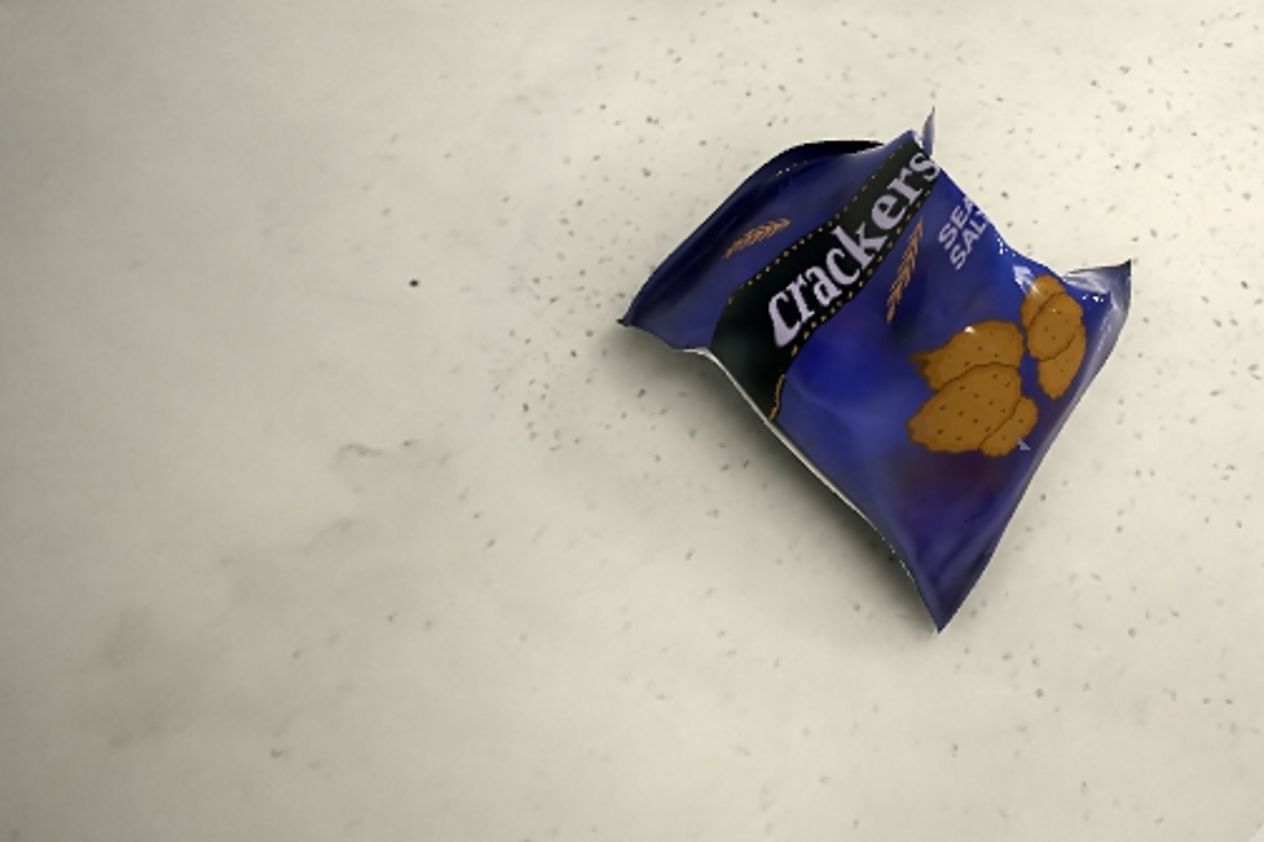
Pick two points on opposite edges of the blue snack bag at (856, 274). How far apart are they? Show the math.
Actual span ≈ 12.5 cm
Edges: (752, 173), (1045, 456)
Span in pixels = √((1045 − 752)² + (456 − 173)²) = 407 px
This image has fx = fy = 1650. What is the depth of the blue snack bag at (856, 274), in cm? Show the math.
Depth = focal length × actual span / span in pixels = 1650 × 12.5 / 407 = 50.7 cm
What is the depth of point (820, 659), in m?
0.507
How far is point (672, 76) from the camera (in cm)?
57.7
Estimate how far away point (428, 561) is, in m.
0.520
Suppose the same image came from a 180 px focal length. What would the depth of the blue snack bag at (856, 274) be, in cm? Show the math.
Depth = focal length × actual span / span in pixels = 180 × 12.5 / 407 = 5.5 cm
